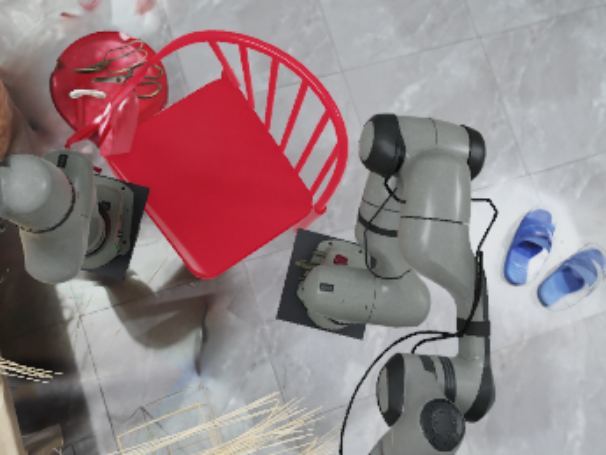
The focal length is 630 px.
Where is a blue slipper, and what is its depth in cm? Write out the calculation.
Position in the image: (522, 248)
Opposite edges: (507, 284), (551, 210)
Span in pixels = sqrt((551 - 507)^2 + (284 - 210)^2) = 86 px
True span: about 30.6 cm
Depth = focal length * true span / span in pixels = 630 * 30.6 / 86 = 224.2 cm
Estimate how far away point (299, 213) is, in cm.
162.8
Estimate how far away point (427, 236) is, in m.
0.95
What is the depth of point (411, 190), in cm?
97.6
